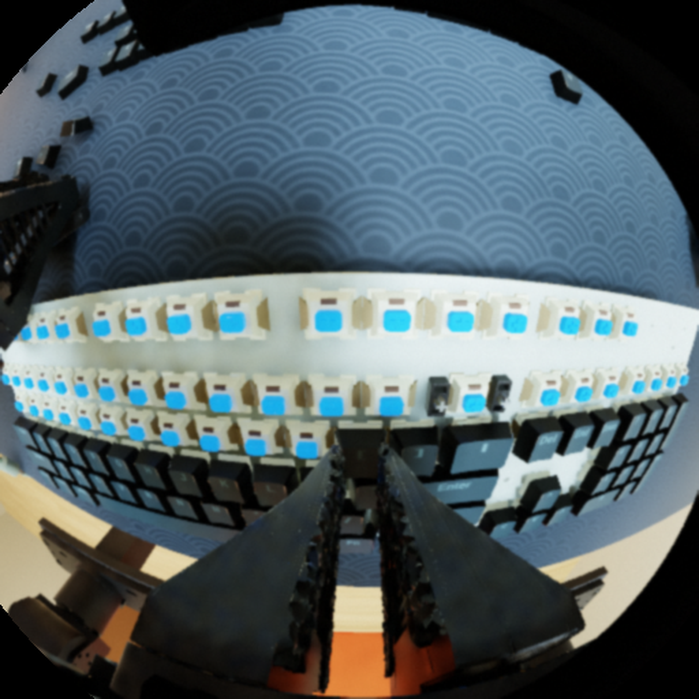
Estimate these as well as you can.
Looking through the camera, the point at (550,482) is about 10.9 centimeters away.
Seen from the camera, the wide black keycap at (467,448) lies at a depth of 9.1 centimeters.
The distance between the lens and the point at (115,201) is 10.9 centimeters.
